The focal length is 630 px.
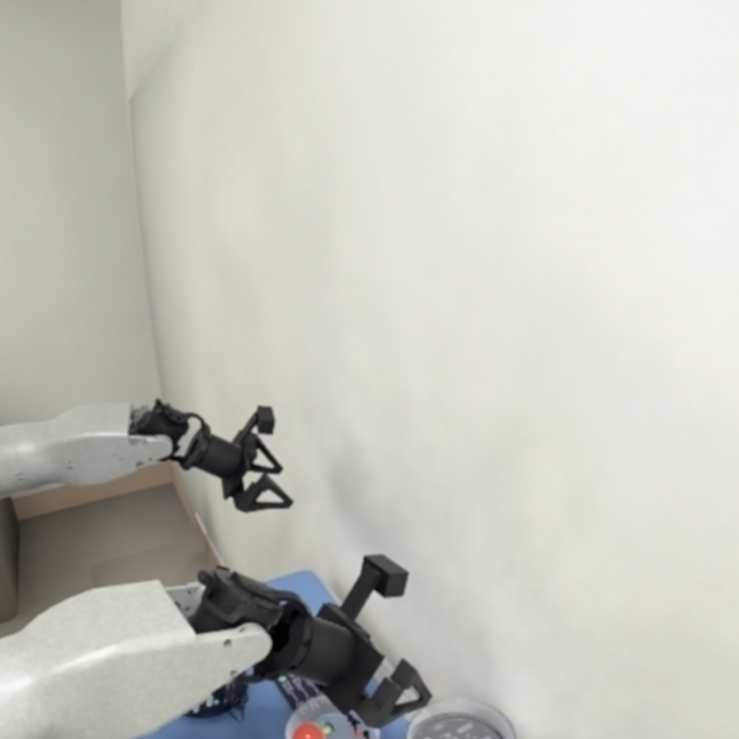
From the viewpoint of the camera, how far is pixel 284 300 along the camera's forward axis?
105.5cm

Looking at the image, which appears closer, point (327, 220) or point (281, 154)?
point (327, 220)

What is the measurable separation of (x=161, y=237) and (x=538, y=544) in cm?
190.5

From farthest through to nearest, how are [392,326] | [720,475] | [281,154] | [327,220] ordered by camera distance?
[281,154] → [327,220] → [392,326] → [720,475]

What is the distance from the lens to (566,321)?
1.564 ft

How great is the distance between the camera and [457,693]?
0.710 metres

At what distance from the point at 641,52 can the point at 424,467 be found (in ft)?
1.635

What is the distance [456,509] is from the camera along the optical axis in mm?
664

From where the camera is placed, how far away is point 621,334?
0.427 meters

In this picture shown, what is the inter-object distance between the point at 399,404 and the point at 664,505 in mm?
387

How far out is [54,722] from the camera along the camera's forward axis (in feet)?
1.122

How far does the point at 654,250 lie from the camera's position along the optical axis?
388mm

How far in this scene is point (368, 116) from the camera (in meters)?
0.697

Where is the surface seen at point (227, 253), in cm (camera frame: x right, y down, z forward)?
(-30.2, -25.8, 133.5)

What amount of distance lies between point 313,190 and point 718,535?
2.278 ft

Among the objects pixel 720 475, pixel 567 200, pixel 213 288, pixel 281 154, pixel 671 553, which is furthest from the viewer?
pixel 213 288

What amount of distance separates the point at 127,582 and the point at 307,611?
2045 mm

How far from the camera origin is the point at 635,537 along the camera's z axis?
432 mm

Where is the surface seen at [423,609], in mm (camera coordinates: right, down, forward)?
(72, 309, 768)

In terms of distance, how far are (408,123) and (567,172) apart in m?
0.234

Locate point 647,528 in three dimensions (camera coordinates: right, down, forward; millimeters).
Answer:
(206, 109, 421)

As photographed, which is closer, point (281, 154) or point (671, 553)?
point (671, 553)

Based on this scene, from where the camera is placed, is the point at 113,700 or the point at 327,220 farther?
the point at 327,220
